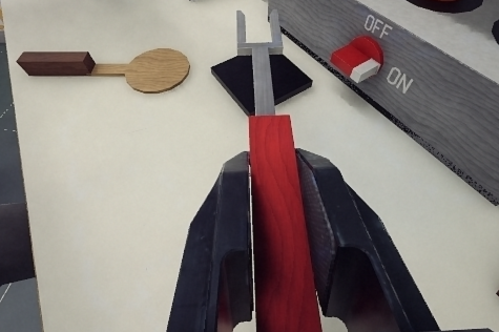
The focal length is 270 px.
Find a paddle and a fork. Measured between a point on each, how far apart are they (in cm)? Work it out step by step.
Paddle: pixel (144, 67), depth ≈ 29.1 cm
Fork: pixel (277, 234), depth ≈ 7.8 cm
Gap in the image plane ≈ 16.3 cm
Depth gap = 29.1 - 7.8 = 21.3 cm
Total distance = √(gap in the image plane² + depth gap²) = √(16.3² + 21.3²) = 26.8 cm
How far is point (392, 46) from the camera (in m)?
0.212
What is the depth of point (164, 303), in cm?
17.2
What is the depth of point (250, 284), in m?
0.061
